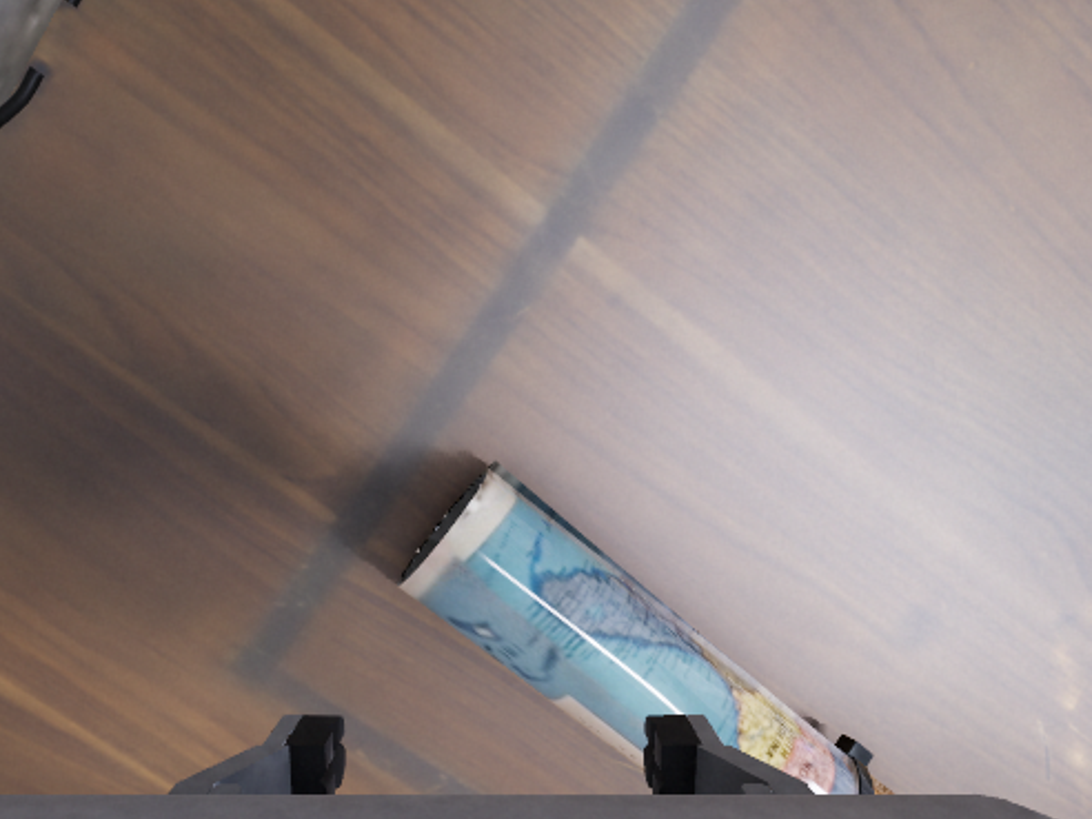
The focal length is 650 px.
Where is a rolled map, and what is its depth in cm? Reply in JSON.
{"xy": [489, 593], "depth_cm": 26.3}
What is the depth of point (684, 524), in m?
0.323
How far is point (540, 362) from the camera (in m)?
0.306
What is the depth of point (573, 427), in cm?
31.3
